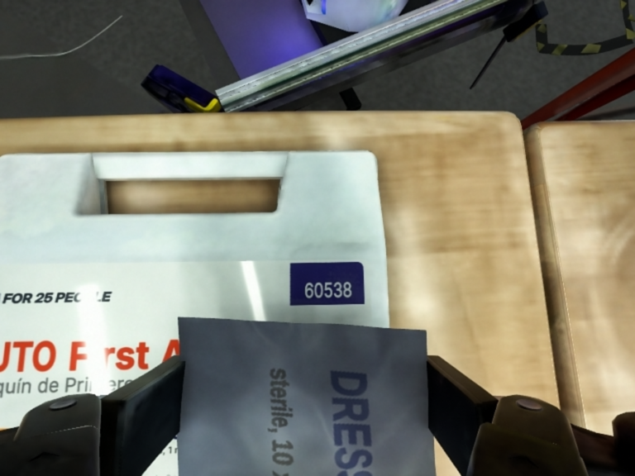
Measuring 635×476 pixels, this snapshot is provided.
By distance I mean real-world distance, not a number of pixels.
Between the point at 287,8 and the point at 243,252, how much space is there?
46.9cm

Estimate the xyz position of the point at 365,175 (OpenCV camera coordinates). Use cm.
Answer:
(2.8, -3.6, 15.9)

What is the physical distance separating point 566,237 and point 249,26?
490 millimetres

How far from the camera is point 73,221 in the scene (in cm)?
14.5

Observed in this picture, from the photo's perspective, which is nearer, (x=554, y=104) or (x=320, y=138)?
(x=320, y=138)

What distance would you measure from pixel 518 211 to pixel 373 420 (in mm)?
157

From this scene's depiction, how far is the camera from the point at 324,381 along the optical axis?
8.9 cm

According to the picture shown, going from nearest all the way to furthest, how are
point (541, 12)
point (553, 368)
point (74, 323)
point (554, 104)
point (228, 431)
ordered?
point (228, 431)
point (74, 323)
point (553, 368)
point (541, 12)
point (554, 104)

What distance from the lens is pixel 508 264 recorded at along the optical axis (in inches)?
6.64

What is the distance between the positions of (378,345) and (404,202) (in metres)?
0.106

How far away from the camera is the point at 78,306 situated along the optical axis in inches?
5.32

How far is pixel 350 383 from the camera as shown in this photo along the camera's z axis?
0.089m

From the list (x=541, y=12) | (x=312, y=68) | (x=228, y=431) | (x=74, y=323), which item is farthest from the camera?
(x=541, y=12)

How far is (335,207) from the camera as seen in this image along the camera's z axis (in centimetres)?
15.0

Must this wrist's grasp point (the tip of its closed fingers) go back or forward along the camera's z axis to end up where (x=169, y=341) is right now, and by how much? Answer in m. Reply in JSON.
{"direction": "forward", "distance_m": 0.024}

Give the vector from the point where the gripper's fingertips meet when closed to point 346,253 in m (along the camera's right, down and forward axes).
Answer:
(0.019, -0.045, 0.031)

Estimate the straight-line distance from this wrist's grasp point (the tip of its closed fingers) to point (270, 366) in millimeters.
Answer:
25

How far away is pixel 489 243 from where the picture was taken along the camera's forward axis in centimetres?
17.0

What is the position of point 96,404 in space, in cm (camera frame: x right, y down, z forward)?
(-4.5, 3.4, 5.5)

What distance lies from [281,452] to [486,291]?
0.471 feet

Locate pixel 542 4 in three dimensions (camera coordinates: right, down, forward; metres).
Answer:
(0.382, -0.396, 0.464)

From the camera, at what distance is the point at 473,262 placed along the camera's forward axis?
16.9 cm

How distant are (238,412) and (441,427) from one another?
0.062m

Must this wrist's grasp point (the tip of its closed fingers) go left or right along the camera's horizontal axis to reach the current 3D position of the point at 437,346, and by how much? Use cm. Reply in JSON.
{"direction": "right", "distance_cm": 7.5}

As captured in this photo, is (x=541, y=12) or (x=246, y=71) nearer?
(x=246, y=71)

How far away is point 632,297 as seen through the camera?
0.549ft

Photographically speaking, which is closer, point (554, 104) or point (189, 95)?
point (189, 95)
